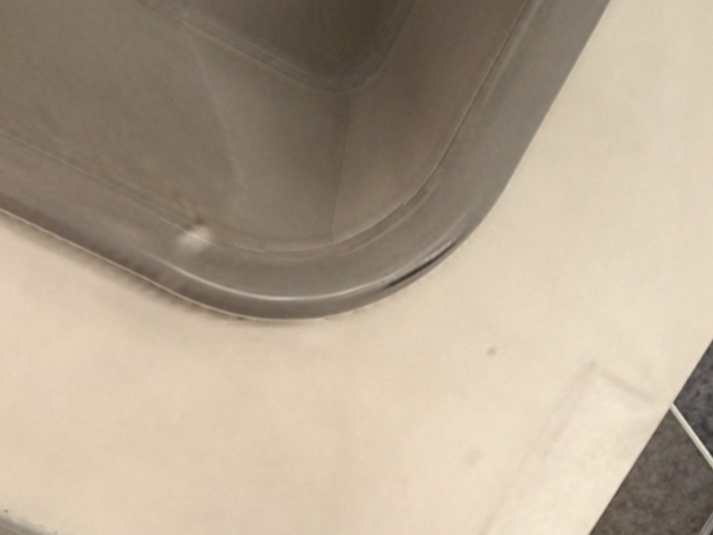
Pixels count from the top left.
1. If you measured straight from the spot at pixel 357,453 to the spot at pixel 561,60 with a ruler, what would you get? (Unit: mm) Answer in a sentence.
Measured in 3D, the distance from the spot at pixel 357,453 to the spot at pixel 561,60 is 75 mm.
2. How far is the spot at pixel 108,500 located from the spot at pixel 347,202? (Unit: mm) Answer in a sentence.
The distance of the spot at pixel 108,500 from the spot at pixel 347,202 is about 66 mm.
3. How far is the spot at pixel 519,375 from where the picture was taken? (Unit: mm) Answer in a sentence.
Looking through the camera, the spot at pixel 519,375 is about 216 mm away.
4. What's the depth to the spot at pixel 260,62? (Unit: mm) Answer in a sentence.
The spot at pixel 260,62 is at a depth of 262 mm.
5. Estimate depth: the spot at pixel 347,202. (Unit: mm) Answer in a sentence.
The depth of the spot at pixel 347,202 is 216 mm.
6. Estimate how far the spot at pixel 260,62 lies from the spot at pixel 519,375 in the physical scene. (Unit: mm) Reply in plain English.
Straight-line distance, the spot at pixel 519,375 to the spot at pixel 260,62: 90 mm.
